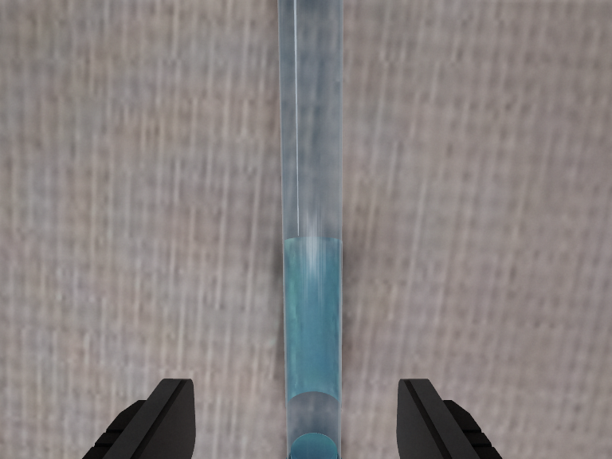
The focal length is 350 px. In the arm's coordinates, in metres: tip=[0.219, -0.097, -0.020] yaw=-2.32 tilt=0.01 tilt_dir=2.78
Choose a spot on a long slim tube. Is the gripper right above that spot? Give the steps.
Long slim tube: pixel (317, 68)
Where the gripper would land: (299, 320)
Gap right in the image: about 0.007 m
Gap up in the image: about 0.104 m
Image right, in the arm's axes = (cos(yaw), sin(yaw)) = (cos(-2.32), sin(-2.32)) = (-0.681, -0.732)
Image up, in the arm's axes = (-sin(yaw), cos(yaw)) = (0.732, -0.681)
Move = gap right * image right + gap up * image up = 0.007 * (-0.681, -0.732) + 0.104 * (0.732, -0.681) = (0.071, -0.076) m
Target = tip + move = (0.219, -0.097) + (0.071, -0.076) = (0.290, -0.173) m
Length of the move = sqrt(0.071^2 + (-0.076)^2) = 0.104 m
Lined up (within 0.02 m)? 0.104 >= 0.02, so no
